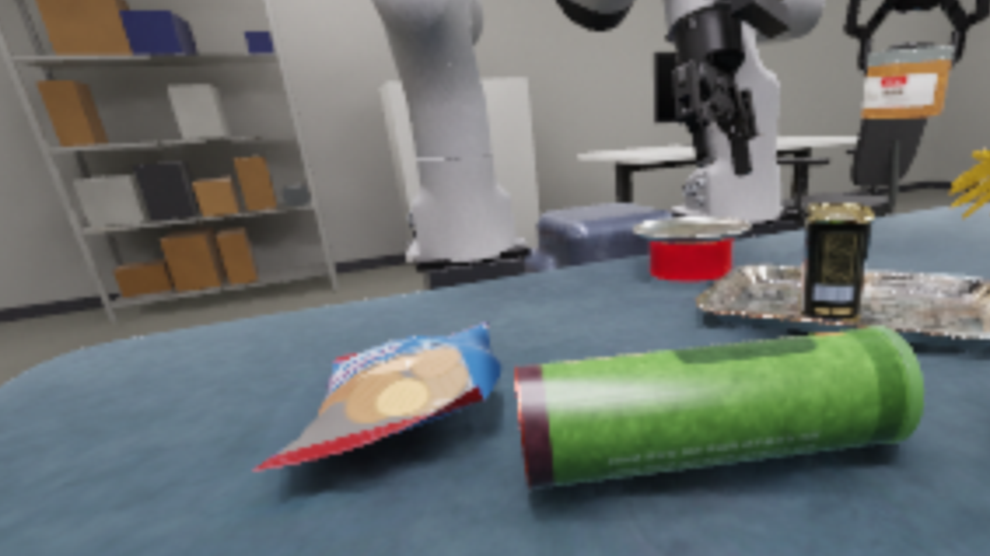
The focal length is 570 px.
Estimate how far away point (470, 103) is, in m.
0.774
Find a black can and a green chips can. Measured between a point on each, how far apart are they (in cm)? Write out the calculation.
Black can: at (841, 267), depth: about 48.9 cm
Green chips can: at (760, 375), depth: about 28.6 cm
Gap in the image plane: about 15.9 cm
Depth gap = 48.9 - 28.6 = 20.3 cm
Straight-line distance = sqrt(gap in the image plane^2 + depth gap^2) = sqrt(15.9^2 + 20.3^2) = 25.8 cm
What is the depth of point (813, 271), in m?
0.503
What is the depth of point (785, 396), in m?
0.284
